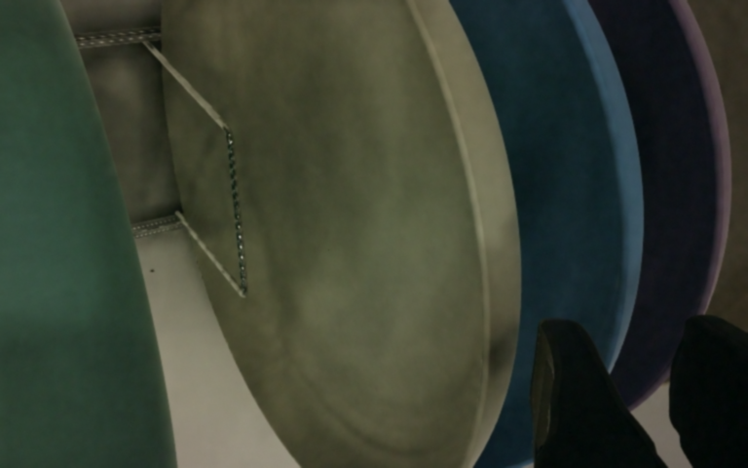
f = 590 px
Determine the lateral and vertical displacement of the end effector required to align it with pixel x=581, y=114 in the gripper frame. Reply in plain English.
To line the gripper up with pixel x=581, y=114 in its own frame, it should move 0.4 centimetres right and 3.6 centimetres up.
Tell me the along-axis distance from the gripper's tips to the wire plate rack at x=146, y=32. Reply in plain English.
In the pointing direction, the distance still to close between the jaws and the wire plate rack at x=146, y=32 is 15.1 centimetres.
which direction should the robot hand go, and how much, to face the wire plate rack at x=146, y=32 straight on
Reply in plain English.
The horizontal and vertical correction to target the wire plate rack at x=146, y=32 is 14.7 centimetres left and 5.0 centimetres up.
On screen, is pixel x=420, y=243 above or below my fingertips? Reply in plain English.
In the picture, pixel x=420, y=243 is above the fingertips.
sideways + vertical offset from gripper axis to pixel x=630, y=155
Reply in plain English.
The sideways and vertical offset from the gripper's axis to pixel x=630, y=155 is 0.5 centimetres right and 3.4 centimetres up.
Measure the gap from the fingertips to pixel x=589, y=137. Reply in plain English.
Distance from the fingertips to pixel x=589, y=137: 6.1 centimetres.
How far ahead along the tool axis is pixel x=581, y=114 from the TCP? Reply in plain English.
Depth-wise, along the approach, pixel x=581, y=114 lies in front of the fingers by 5.5 centimetres.
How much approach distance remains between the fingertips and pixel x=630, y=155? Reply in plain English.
Along the tool axis, pixel x=630, y=155 sits beyond the tool tip by 2.2 centimetres.
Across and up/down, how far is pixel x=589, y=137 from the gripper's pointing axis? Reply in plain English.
The sideways and vertical offset from the gripper's axis to pixel x=589, y=137 is 0.6 centimetres right and 3.1 centimetres up.
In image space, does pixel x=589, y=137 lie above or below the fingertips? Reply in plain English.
Pixel x=589, y=137 appears above the fingertips in the camera image.
